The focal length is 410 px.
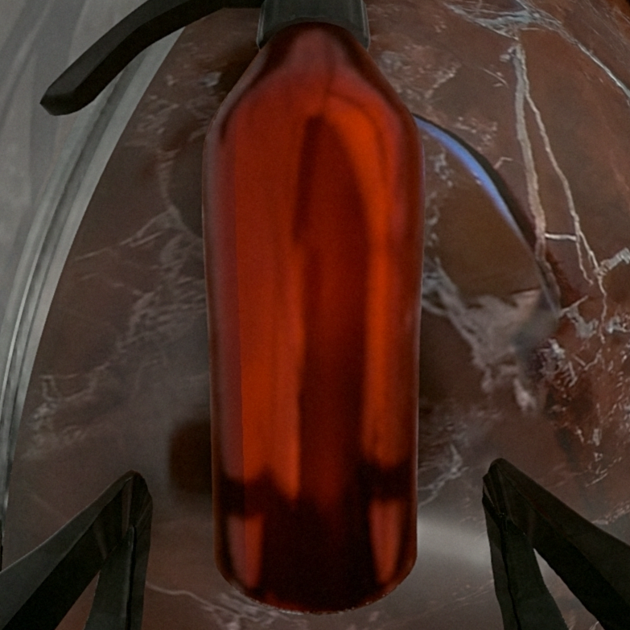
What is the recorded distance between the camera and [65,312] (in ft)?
0.362

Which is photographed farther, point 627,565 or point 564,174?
point 564,174

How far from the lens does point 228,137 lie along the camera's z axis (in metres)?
0.068

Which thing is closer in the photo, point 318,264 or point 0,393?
point 318,264

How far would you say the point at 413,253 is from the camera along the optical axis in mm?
73

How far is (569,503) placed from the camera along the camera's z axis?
114 millimetres

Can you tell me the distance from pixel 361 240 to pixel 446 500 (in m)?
0.090

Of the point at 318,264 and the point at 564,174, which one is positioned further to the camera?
the point at 564,174

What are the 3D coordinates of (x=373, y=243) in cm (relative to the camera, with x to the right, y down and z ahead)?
(1.0, -1.2, 6.6)

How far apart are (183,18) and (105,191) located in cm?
5.6

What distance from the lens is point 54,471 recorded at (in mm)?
111

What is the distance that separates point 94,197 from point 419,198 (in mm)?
95

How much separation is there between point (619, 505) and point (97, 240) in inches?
8.05

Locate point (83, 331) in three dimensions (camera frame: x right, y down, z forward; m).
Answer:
(-0.070, 0.005, 0.111)

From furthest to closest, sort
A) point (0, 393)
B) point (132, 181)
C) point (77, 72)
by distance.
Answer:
point (0, 393), point (132, 181), point (77, 72)

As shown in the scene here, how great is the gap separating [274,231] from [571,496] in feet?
0.433

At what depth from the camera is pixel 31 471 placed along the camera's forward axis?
111 millimetres

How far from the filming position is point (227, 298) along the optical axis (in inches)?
2.78

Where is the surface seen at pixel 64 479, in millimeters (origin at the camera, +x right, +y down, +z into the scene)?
(-83, 54, 111)

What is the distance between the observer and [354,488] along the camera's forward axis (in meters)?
0.066

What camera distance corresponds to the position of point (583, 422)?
0.114 metres

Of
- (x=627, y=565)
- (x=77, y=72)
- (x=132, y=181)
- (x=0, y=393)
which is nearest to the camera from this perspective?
(x=627, y=565)

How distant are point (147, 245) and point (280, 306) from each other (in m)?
0.065
